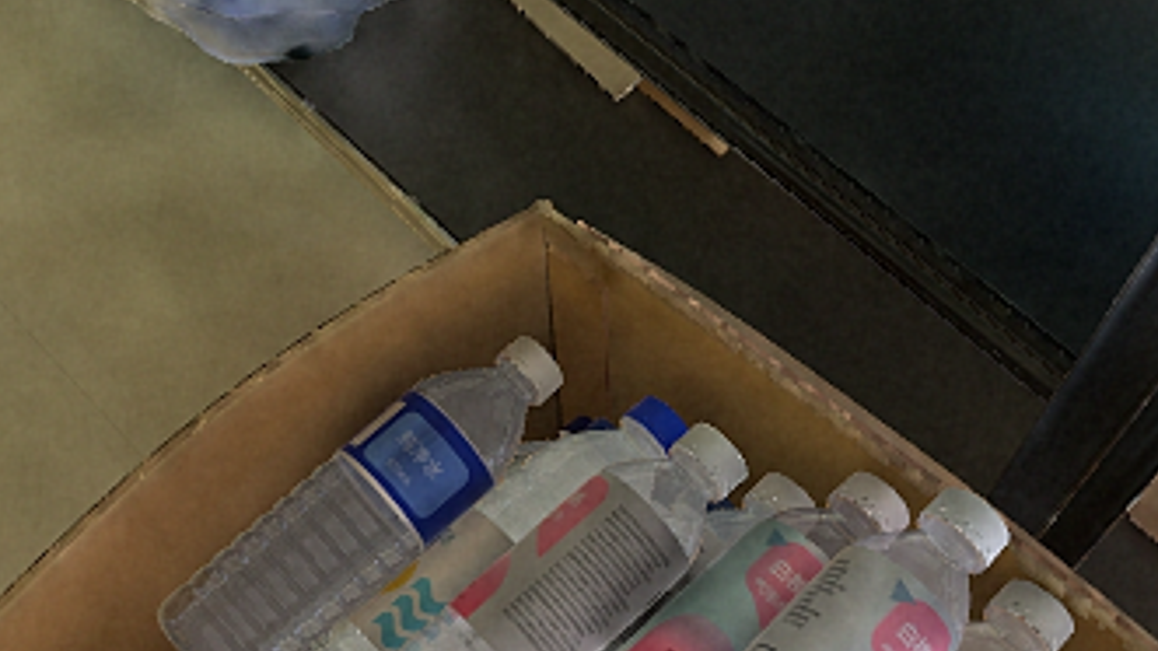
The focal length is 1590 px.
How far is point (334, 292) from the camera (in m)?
1.23
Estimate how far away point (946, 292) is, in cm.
70.2
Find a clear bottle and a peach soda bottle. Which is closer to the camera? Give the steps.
Clear bottle: pixel (285, 603), depth ~ 71.8 cm
Peach soda bottle: pixel (645, 512), depth ~ 65.3 cm
Comparison: 65.3 < 71.8
Closer: peach soda bottle
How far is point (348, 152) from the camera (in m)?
1.18
